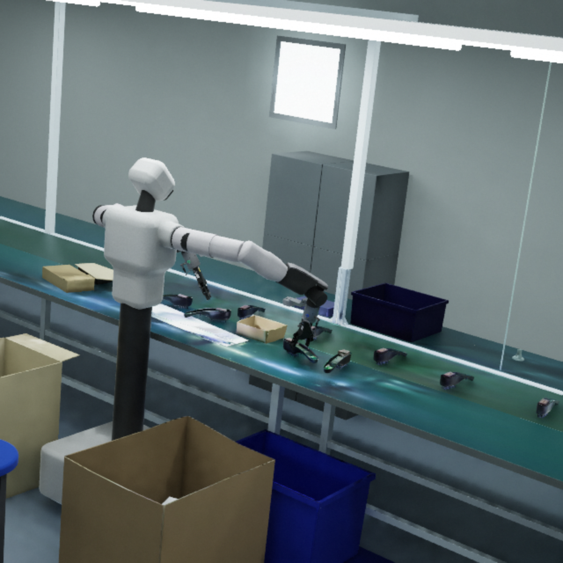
The distance from the dark tote at x=388, y=310 to the closed brown box at x=60, y=274 is 1.53m.
The estimated depth of the dark tote at x=388, y=310 from the camera is 4.65m.
Taking depth into account, pixel x=138, y=401 and pixel x=216, y=533 are 0.80m apart.
From the viewpoint of this photo, the closed brown box at x=60, y=274 is 4.90m away.
Seen from the camera, pixel x=149, y=462 lies at a depth of 4.13m.
The distance between the lens and the large white sheet at x=167, y=313 is 4.64m.
Along the camera's viewing axis, pixel x=428, y=372 is 4.26m out.
